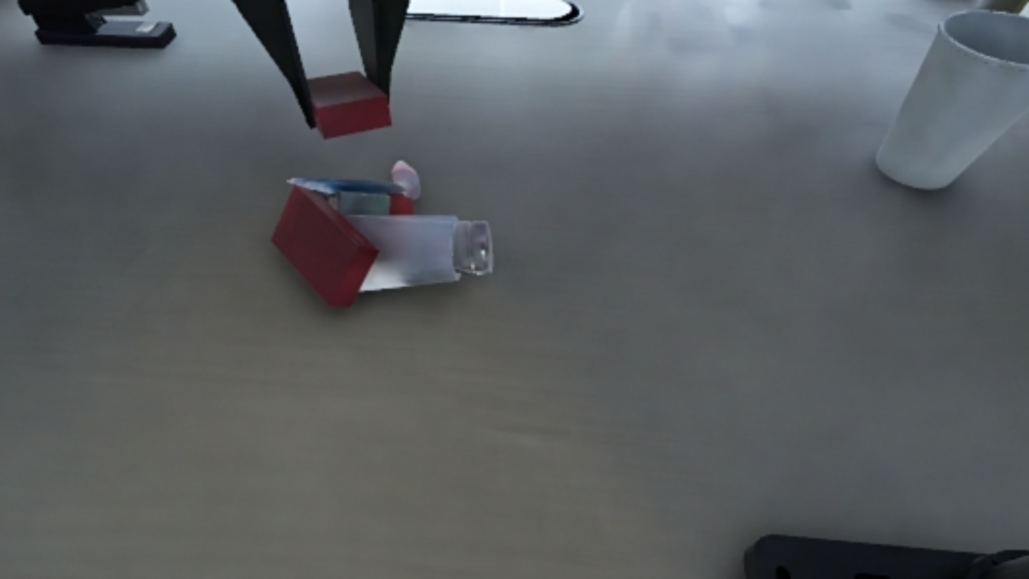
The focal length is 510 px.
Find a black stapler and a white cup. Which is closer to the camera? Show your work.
Black stapler: pixel (72, 10), depth ~ 46.1 cm
White cup: pixel (1024, 53), depth ~ 32.4 cm
Compare the depths: 32.4 < 46.1
Closer: white cup
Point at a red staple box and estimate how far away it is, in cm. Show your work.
Pixel: (332, 101)
Endpoints: (312, 109), (387, 94)
Size in the image = sqrt((387 - 312)**2 + (109 - 94)**2) = 76 px
Real size ~ 4.2 cm
Depth = focal length * real size / size in the image = 510 * 4.2 / 76 = 28.2 cm
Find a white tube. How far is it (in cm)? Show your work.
Pixel: (419, 239)
Endpoints: (401, 215), (403, 286)
Size in the image = sqrt((403 - 401)**2 + (286 - 215)**2) = 71 px
Real size ~ 4.1 cm
Depth = focal length * real size / size in the image = 510 * 4.1 / 71 = 29.5 cm
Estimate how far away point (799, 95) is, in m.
0.436
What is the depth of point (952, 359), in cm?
27.7
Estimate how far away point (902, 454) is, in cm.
24.5
